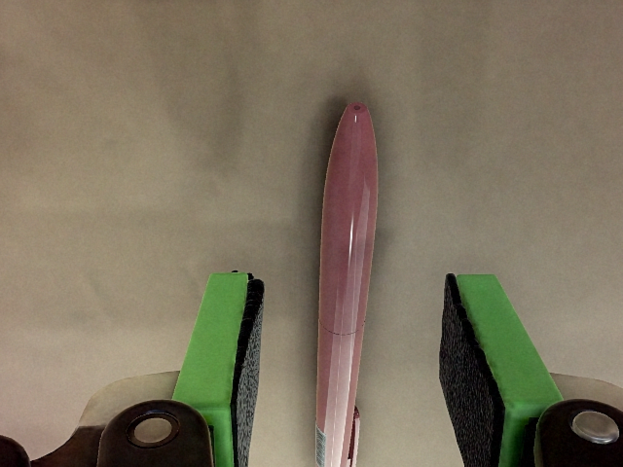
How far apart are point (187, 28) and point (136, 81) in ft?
0.044

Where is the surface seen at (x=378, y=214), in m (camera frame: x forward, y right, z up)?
(0.133, 0.013, 0.004)

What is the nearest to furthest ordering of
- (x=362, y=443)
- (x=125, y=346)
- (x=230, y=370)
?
(x=230, y=370) → (x=125, y=346) → (x=362, y=443)

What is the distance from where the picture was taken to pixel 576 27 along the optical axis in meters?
0.104

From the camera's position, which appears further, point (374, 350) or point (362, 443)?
point (362, 443)

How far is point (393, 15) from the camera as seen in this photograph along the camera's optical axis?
102 mm

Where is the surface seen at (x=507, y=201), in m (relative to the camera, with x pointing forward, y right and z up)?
(0.130, 0.038, 0.006)

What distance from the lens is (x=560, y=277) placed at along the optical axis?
0.146 m

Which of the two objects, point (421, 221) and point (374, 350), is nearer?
point (421, 221)

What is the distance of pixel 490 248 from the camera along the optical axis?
14.0cm

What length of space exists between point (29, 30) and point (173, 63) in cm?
2.2

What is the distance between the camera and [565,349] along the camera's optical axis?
0.545 feet

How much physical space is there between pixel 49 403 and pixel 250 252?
0.086 metres

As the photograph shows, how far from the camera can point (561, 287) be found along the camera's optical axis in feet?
0.488

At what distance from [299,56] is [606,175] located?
0.062m

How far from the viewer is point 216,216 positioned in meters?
0.134

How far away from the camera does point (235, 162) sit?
4.86 inches

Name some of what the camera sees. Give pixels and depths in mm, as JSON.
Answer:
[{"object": "pen", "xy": [346, 218], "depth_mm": 119}]
